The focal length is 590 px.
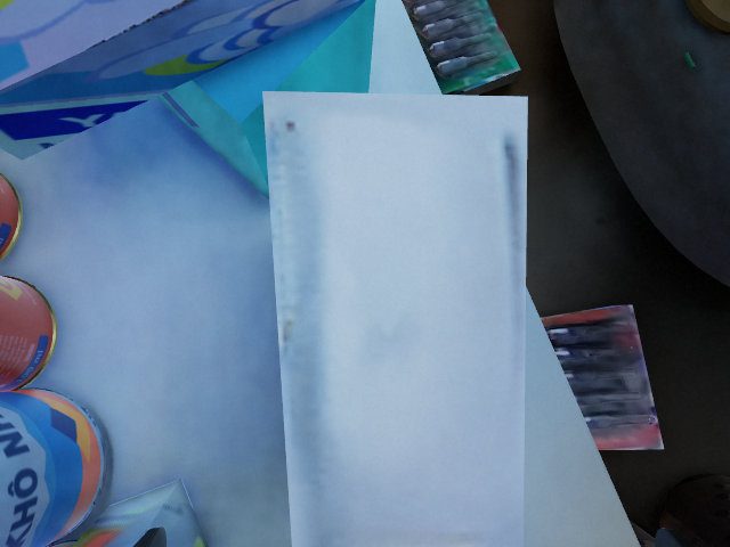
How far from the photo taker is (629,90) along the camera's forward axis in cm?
50.0

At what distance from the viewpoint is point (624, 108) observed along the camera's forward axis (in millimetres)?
519

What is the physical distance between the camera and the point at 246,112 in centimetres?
18.4

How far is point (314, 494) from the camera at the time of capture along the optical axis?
5.04 inches

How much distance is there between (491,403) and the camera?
0.438ft

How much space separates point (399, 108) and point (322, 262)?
0.04 meters

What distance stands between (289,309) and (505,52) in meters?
0.57

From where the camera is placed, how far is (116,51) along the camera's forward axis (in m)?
0.15

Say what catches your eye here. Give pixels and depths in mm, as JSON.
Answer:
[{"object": "white carton", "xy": [367, 244], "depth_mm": 136}]

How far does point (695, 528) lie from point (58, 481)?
0.54 metres

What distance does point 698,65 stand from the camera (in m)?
0.42

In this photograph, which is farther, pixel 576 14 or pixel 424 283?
pixel 576 14

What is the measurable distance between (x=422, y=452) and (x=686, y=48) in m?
0.42

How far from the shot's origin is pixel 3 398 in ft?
0.74

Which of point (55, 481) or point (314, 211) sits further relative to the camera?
point (55, 481)

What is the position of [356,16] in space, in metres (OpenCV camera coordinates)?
(-0.003, -0.085, 0.194)

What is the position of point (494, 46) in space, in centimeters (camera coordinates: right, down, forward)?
(13.8, -24.2, 62.4)
